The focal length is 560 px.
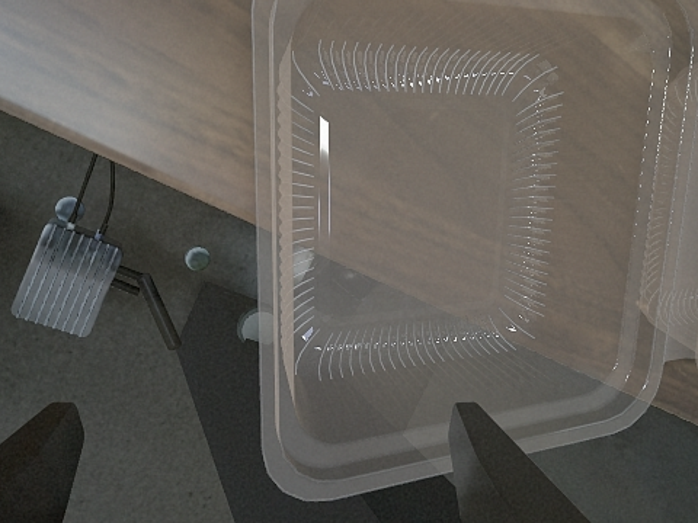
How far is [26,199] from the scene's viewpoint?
0.890 meters

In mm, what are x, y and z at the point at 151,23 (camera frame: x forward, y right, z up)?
(142, -51, 62)

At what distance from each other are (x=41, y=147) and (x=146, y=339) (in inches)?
14.93

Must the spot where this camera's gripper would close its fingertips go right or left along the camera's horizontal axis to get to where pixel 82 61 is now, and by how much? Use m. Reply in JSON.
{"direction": "left", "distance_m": 0.051}

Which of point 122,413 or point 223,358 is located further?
point 122,413

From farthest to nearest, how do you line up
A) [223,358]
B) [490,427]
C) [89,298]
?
[223,358]
[89,298]
[490,427]

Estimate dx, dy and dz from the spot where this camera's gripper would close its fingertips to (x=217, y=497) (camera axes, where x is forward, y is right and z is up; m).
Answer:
(1.028, -0.257, -0.457)

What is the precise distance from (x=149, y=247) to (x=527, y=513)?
0.985m

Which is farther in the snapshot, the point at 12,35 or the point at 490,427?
the point at 12,35

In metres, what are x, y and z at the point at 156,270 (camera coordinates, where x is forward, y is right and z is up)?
(0.997, -0.353, -0.017)

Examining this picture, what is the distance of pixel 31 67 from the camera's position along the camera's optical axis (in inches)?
5.22

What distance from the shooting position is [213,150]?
154 mm

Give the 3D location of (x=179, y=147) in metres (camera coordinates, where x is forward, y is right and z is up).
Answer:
(0.150, -0.047, 0.031)

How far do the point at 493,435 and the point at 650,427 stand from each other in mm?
880

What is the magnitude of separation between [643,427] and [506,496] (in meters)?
0.895

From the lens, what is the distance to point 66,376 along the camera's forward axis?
3.178 feet

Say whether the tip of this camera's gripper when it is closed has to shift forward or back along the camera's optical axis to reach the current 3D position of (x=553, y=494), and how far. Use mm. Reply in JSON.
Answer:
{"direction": "back", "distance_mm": 23}

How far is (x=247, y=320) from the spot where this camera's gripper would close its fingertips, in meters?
0.631

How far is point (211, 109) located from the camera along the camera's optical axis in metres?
0.152

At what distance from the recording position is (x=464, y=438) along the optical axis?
0.099 meters

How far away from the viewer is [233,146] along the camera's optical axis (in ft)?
0.513

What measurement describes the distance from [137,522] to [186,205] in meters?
0.635

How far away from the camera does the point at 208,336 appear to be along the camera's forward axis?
0.878 m

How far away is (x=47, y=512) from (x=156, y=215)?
0.943m

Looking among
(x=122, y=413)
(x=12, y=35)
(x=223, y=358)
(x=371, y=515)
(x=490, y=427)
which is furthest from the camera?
(x=122, y=413)

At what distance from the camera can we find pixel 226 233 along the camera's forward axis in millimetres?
1036
